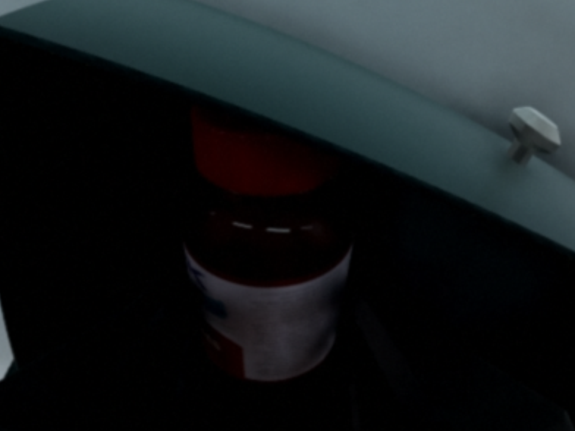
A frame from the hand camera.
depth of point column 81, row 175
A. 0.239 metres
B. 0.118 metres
B. 0.118 metres
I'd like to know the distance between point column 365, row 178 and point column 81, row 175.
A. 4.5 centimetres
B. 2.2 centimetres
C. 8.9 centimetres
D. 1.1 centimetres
C. 8.9 centimetres
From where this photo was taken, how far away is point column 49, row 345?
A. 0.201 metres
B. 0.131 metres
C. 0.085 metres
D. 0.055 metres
B. 0.131 metres
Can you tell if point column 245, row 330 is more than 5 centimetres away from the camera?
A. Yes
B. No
A. Yes
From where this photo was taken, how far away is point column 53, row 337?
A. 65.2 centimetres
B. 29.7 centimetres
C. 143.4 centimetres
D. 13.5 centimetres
D. 13.5 centimetres
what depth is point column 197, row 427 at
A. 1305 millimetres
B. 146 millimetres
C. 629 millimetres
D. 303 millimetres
B. 146 millimetres
